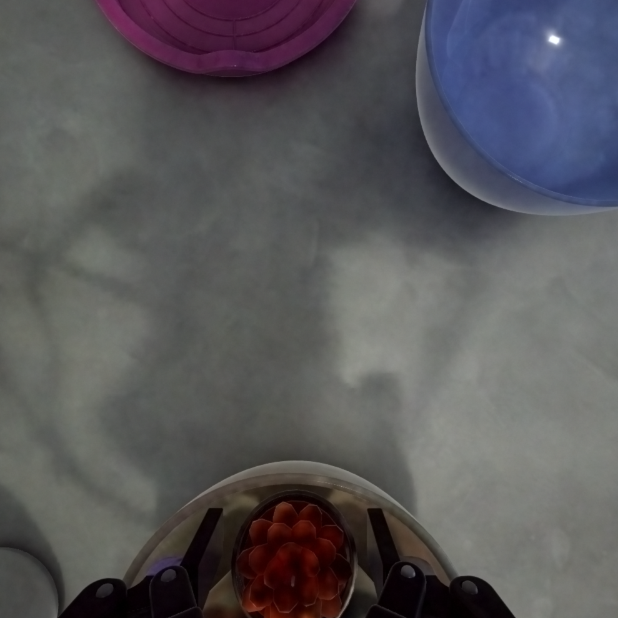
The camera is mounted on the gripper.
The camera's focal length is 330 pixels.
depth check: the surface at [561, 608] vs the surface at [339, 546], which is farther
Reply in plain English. the surface at [561, 608]
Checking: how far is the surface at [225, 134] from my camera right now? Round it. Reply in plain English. That's 21 cm.
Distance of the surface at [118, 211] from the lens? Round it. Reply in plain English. Roughly 21 cm from the viewpoint.
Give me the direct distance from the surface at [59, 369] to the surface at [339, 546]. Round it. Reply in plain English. It's about 19 cm.
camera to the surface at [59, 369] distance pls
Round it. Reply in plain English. Roughly 21 cm.
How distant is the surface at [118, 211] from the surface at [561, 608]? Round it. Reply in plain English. Straight line: 37 cm.
